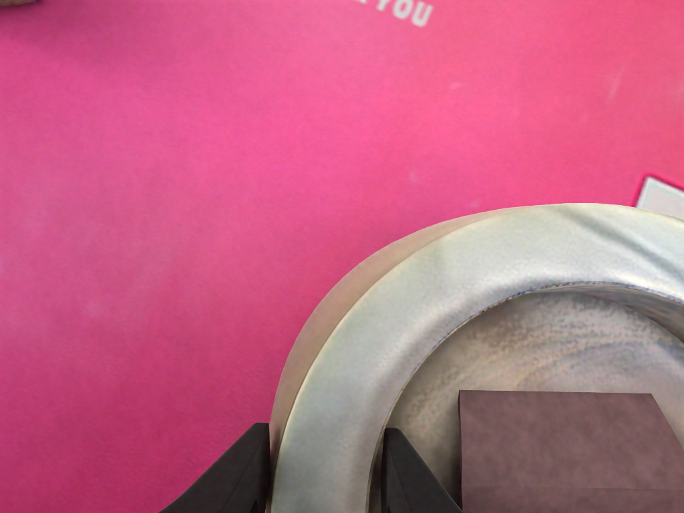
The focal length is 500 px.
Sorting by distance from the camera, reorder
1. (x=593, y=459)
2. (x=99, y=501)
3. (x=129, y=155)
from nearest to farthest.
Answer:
(x=593, y=459), (x=99, y=501), (x=129, y=155)

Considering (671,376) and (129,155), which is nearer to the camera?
(671,376)

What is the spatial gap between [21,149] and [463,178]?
218 millimetres

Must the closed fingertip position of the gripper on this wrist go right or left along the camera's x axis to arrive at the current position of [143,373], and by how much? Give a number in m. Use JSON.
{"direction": "left", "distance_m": 0.088}

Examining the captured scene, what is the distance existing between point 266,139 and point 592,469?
0.652 ft

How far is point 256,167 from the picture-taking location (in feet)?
0.804

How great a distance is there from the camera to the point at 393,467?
84mm

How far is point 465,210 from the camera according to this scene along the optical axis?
0.801 feet

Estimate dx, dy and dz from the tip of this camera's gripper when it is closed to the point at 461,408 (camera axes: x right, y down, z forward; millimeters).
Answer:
(29, -8, 3)

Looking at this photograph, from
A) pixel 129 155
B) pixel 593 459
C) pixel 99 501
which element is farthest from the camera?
pixel 129 155

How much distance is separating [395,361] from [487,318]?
31mm

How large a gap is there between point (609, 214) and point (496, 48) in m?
0.188

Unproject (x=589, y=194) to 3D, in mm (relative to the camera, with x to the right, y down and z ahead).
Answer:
(122, -31, 247)

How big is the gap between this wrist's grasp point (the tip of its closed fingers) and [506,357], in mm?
45

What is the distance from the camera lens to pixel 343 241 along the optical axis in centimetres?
24.1

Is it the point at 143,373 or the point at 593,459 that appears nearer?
the point at 593,459

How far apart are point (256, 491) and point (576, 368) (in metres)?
0.074

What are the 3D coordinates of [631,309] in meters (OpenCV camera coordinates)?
(0.067, 0.012, 0.115)

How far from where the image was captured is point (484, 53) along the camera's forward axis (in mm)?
256

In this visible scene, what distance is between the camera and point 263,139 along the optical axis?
0.247 meters

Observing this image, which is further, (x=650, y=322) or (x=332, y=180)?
(x=332, y=180)

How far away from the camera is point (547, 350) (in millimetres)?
113

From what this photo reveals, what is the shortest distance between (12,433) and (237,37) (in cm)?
21.7

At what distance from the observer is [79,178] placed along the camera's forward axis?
242 mm

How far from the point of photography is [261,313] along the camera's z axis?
235 millimetres

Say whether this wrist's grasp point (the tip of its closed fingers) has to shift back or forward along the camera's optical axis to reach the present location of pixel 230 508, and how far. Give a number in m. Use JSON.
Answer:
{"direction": "back", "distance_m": 0.034}

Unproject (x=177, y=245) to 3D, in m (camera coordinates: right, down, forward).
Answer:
(-0.079, -0.005, 0.239)
